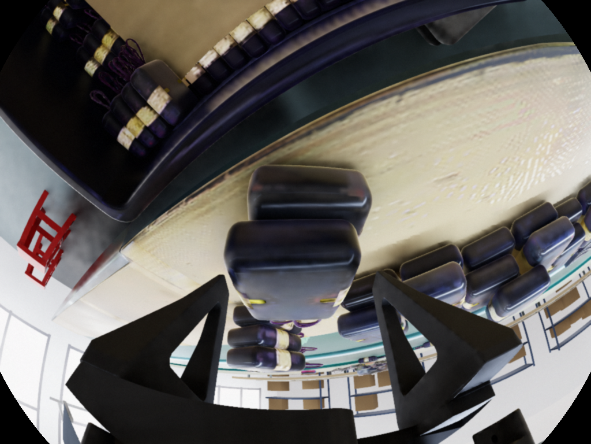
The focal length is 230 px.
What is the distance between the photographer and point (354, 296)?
19.3cm

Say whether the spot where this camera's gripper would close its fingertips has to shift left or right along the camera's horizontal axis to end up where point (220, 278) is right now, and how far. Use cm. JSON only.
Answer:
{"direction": "left", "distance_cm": 3.9}

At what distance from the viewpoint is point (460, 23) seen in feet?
1.147

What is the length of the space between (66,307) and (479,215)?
1.004 m

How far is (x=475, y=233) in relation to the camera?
0.162m

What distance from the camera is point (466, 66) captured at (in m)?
0.065

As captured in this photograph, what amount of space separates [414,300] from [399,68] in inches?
34.98

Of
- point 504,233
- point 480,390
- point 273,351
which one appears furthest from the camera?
point 273,351

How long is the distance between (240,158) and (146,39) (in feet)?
0.763

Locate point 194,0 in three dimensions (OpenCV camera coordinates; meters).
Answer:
(-0.113, -0.246, 0.150)

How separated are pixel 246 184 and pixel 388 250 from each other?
0.122 m

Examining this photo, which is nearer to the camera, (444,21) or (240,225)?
(240,225)

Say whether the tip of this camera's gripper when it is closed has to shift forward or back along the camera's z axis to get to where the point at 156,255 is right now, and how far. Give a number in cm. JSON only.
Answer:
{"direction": "forward", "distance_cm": 5.9}

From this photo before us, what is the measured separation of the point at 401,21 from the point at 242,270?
0.535 ft

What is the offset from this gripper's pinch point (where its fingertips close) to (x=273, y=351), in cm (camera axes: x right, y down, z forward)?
(-2.6, 10.6, 10.2)

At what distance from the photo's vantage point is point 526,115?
0.246 feet

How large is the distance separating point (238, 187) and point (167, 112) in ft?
0.557

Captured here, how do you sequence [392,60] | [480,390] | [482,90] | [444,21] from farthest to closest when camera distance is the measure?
[392,60]
[444,21]
[482,90]
[480,390]

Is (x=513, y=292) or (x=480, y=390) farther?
(x=513, y=292)

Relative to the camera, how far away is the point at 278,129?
85.2 cm

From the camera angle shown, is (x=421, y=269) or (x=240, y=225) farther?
(x=421, y=269)

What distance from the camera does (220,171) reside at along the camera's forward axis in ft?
0.508

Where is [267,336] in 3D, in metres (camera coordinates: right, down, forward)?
(-0.030, 0.123, 0.222)

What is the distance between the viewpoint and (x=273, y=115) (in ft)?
2.647

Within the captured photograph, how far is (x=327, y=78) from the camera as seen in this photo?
0.694 meters

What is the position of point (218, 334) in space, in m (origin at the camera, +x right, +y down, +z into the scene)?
(-0.036, 0.053, 0.095)

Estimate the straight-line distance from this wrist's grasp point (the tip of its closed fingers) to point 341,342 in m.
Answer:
0.535
